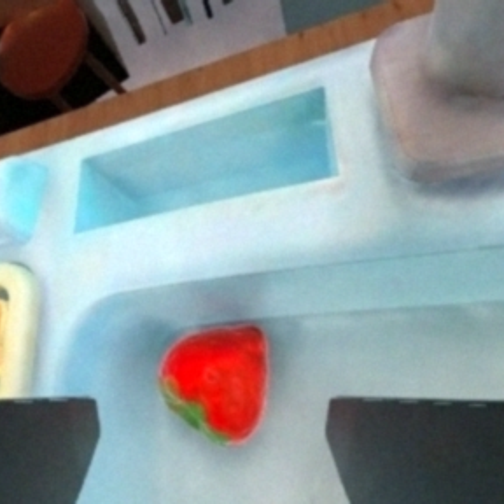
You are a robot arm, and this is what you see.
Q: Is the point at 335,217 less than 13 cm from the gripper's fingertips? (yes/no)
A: yes
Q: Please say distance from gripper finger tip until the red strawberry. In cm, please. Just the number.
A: 2.9
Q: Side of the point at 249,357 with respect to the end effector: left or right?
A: right
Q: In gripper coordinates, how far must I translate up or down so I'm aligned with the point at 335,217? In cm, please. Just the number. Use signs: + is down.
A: -4.2
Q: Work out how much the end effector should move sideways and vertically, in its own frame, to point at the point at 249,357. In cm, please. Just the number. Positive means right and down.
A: [1.3, 1.0]
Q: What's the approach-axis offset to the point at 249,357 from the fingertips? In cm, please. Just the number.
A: 3.5
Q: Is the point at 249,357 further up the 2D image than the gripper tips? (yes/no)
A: yes
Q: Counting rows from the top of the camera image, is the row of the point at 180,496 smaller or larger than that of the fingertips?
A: larger
